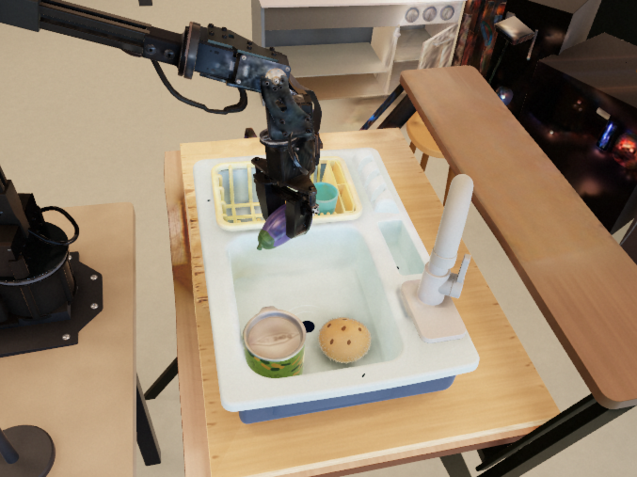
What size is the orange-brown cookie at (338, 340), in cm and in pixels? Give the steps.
Actual size ≈ 5.8 cm
Edge pixels: (318, 340), (370, 340)
Size in the image = 370 - 318 = 52 px
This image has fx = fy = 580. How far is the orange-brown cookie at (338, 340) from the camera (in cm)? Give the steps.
Depth = focal length · actual size / size in the image = 580 · 5.8 / 52 = 64.7 cm
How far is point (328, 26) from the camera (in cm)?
230.1
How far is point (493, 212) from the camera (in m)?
0.734
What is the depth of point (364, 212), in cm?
73.5
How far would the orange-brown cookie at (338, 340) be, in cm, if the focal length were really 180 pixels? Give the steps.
Depth = focal length · actual size / size in the image = 180 · 5.8 / 52 = 20.1 cm
